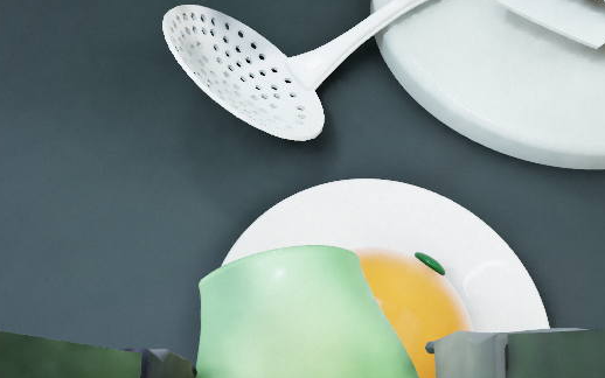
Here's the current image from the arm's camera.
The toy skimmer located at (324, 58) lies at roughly 29.5 cm from the camera.
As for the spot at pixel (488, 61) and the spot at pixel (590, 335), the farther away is the spot at pixel (488, 61).
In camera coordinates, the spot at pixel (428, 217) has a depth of 26.3 cm.
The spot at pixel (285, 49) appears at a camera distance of 31.0 cm.
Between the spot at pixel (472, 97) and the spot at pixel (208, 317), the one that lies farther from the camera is the spot at pixel (472, 97).
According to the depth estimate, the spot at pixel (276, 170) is 28.1 cm from the camera.
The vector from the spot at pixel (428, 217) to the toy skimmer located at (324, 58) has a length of 7.1 cm.
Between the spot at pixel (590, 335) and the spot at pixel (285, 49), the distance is 24.6 cm.
